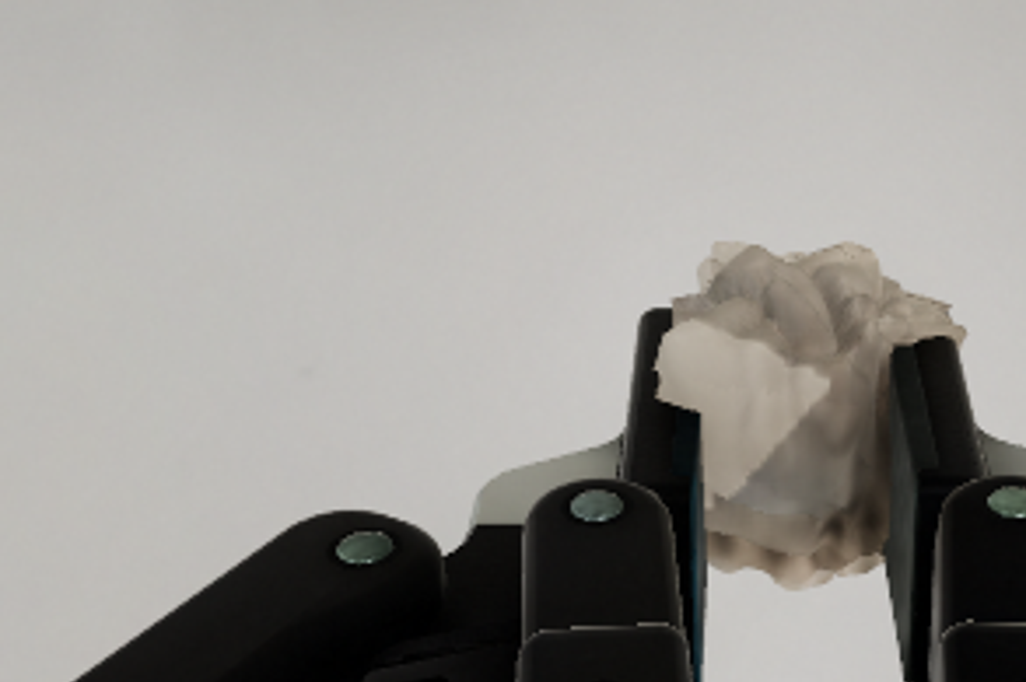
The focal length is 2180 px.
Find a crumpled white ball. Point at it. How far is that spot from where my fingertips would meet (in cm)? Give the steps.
Where the fingertips would meet: at (795, 399), depth ≈ 22.2 cm
Crumpled white ball: at (810, 407), depth ≈ 19.7 cm
Ahead = object depth − fingertip depth = 19.7 − 22.2 = -2.5 cm
Right of the fingertips ≈ 0.1 cm
Down from the fingertips ≈ -0.3 cm
Distance = √(ahead² + right² + down²) = √((-2.5)² + 0.1² + (-0.3)²) = 2.5 cm
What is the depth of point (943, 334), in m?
0.210
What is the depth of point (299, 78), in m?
0.374
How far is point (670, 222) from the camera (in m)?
0.393
